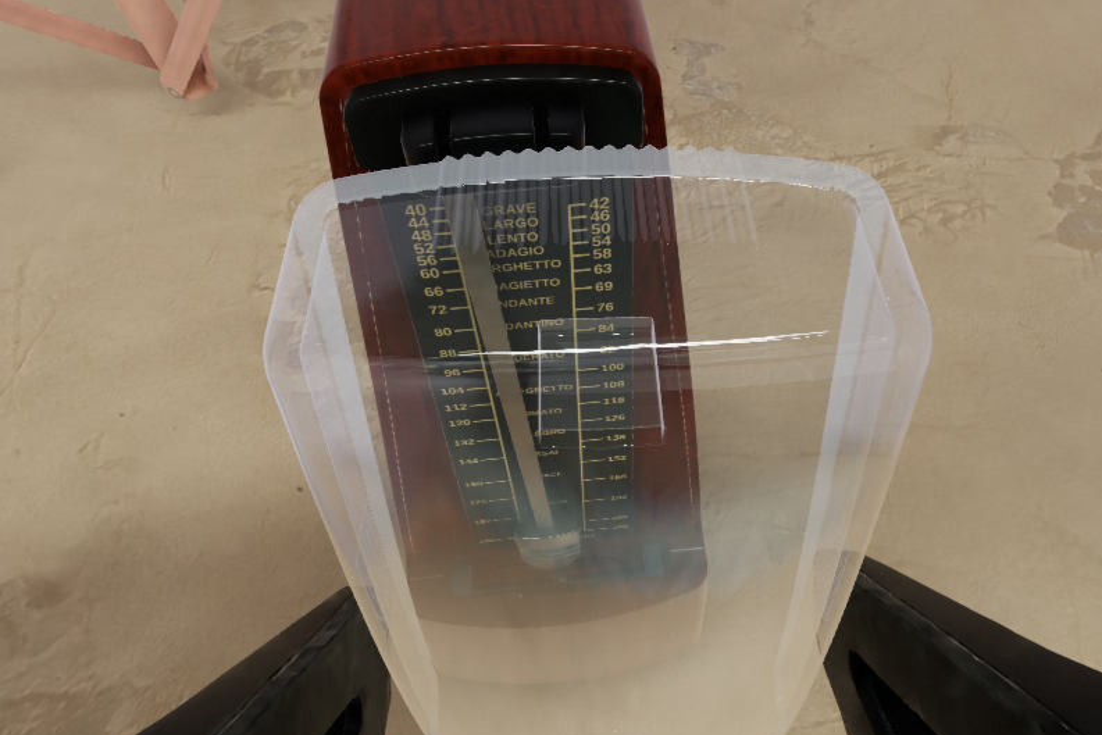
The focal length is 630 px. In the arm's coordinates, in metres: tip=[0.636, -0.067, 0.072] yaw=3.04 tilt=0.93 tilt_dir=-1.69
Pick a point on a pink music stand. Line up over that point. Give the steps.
Pink music stand: at (159, 29)
Where the gripper would land: (594, 666)
Error right in the picture ≈ -0.182 m
Error up in the picture ≈ 0.270 m
Picture right, in the arm's axes = (cos(yaw), sin(yaw)) = (cos(3.04), sin(3.04)) = (-0.995, 0.101)
Picture up, in the arm's axes = (-sin(yaw), cos(yaw)) = (-0.101, -0.995)
Move = error right · picture right + error up · picture up = -0.182 · (-0.995, 0.101) + 0.270 · (-0.101, -0.995) = (0.154, -0.287) m
Goal = tip + move = (0.636, -0.067) + (0.154, -0.287) = (0.790, -0.354) m
Distance to move = √(0.154² + (-0.287)²) = 0.326 m
Lined up before moving (within 0.02 m)? 0.326 ≥ 0.02, so no
